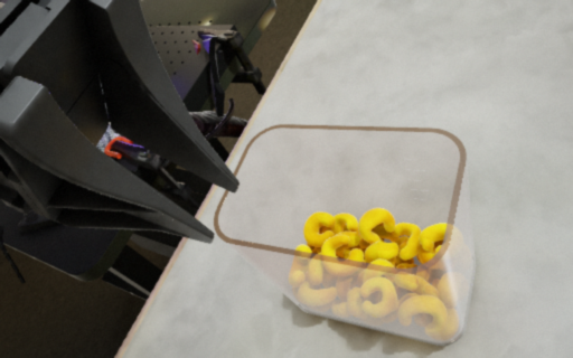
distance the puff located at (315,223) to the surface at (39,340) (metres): 1.495
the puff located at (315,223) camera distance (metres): 0.415
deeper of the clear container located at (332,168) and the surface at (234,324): surface at (234,324)
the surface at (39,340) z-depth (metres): 1.540
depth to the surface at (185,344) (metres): 0.448
